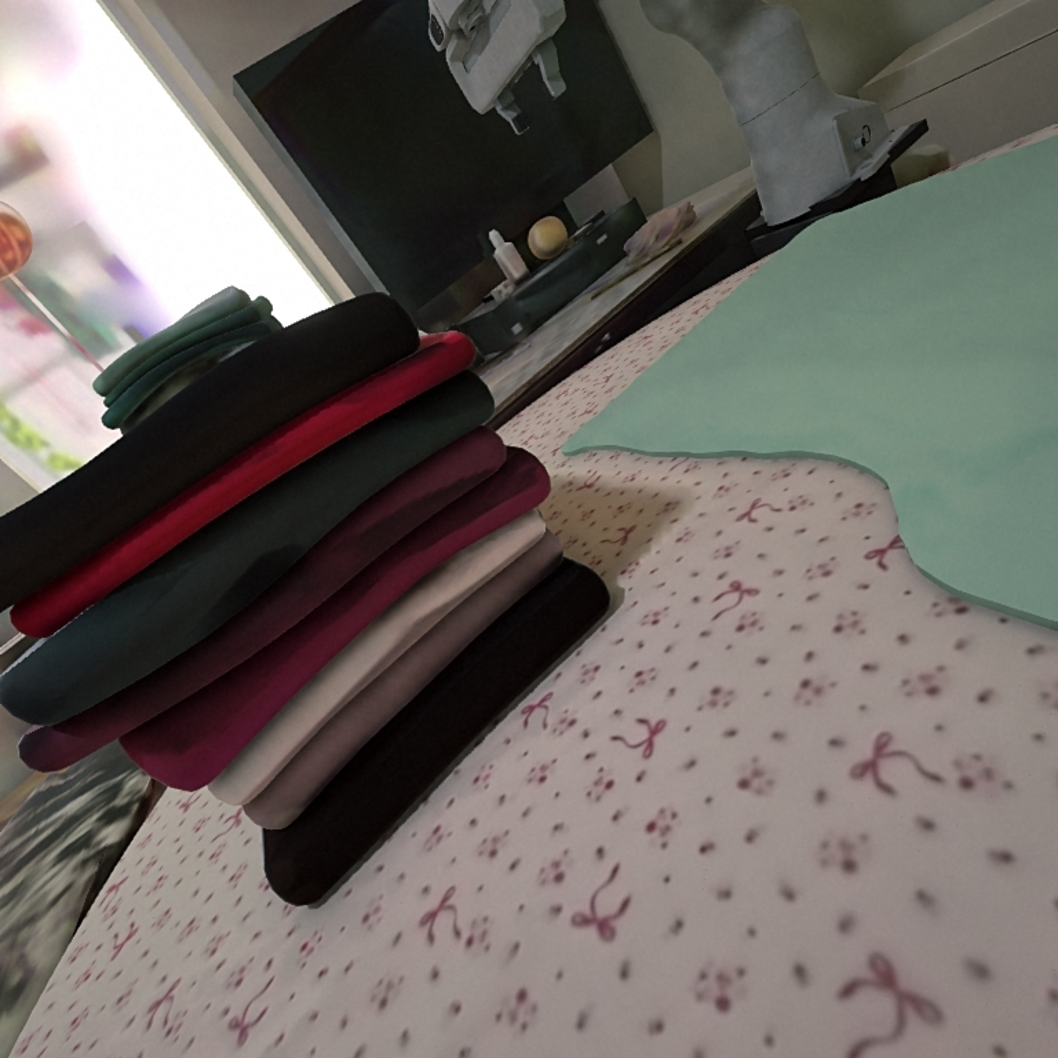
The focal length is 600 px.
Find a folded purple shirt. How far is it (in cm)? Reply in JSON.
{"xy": [123, 710], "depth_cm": 29.1}
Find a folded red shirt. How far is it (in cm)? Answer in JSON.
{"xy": [102, 568], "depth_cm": 27.5}
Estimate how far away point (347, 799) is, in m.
0.35
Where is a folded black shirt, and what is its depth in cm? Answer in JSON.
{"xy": [285, 356], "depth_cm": 28.8}
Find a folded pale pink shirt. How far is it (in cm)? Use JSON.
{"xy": [453, 579], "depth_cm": 36.8}
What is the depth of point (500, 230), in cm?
127.2
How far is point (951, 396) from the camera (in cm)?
35.9
